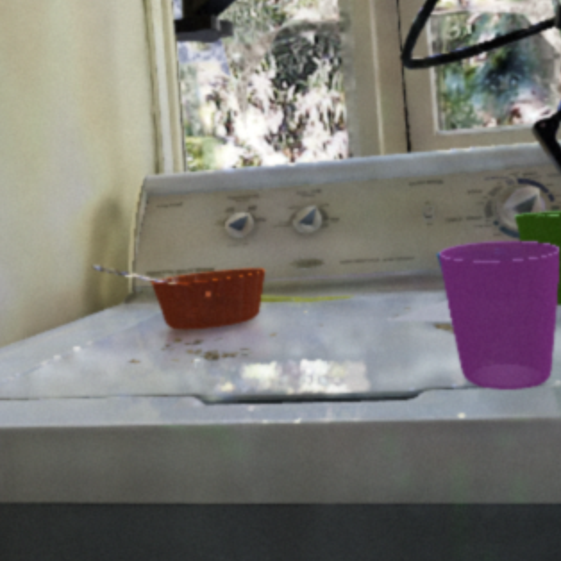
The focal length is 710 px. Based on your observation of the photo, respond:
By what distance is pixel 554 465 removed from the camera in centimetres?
38.4

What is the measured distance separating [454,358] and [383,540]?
16.3 centimetres

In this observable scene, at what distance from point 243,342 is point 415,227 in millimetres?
389

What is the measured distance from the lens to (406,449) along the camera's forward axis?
1.311ft

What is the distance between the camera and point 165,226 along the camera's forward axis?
1.034 metres

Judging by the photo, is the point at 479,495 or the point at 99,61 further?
the point at 99,61

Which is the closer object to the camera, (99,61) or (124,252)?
(99,61)

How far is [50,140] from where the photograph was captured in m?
0.947

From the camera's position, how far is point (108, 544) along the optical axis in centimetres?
45.2

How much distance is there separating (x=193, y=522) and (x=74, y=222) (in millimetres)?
652

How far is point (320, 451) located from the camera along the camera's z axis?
41.0 cm

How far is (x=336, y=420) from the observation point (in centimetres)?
40.9

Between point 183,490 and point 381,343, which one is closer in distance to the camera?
point 183,490

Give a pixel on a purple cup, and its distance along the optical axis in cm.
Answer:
(490,347), 44.9 cm

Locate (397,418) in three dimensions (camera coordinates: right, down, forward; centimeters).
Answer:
(6.5, 7.5, 40.3)

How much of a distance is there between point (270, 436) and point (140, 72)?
97.1cm

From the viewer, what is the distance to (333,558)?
0.423 meters

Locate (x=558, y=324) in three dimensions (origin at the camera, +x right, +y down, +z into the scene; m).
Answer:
(0.245, 0.037, 0.628)
